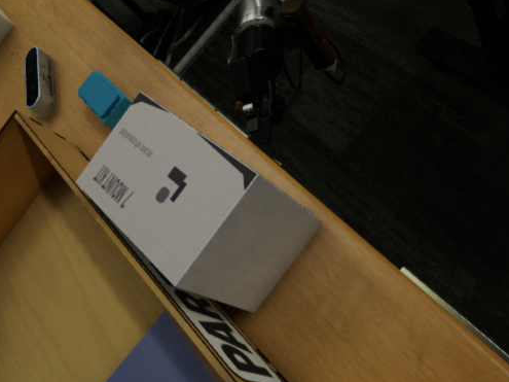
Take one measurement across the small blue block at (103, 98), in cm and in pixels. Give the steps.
True size: about 3.3 cm
Endpoints: (92, 110), (116, 86)
Size in the image = sqrt((116 - 92)^2 + (110 - 86)^2) = 34 px
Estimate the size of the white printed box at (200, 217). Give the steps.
True size: about 15.6 cm
Endpoints: (102, 144), (280, 277)
Size in the image = sqrt((280 - 102)^2 + (277 - 144)^2) = 222 px
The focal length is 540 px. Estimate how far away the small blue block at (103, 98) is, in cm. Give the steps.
Depth = focal length * true size / size in the image = 540 * 3.3 / 34 = 52.4 cm
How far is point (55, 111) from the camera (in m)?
0.596
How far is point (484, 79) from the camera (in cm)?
125.6
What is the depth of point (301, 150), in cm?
157.7
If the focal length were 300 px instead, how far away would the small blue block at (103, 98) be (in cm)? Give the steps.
Depth = focal length * true size / size in the image = 300 * 3.3 / 34 = 29.1 cm
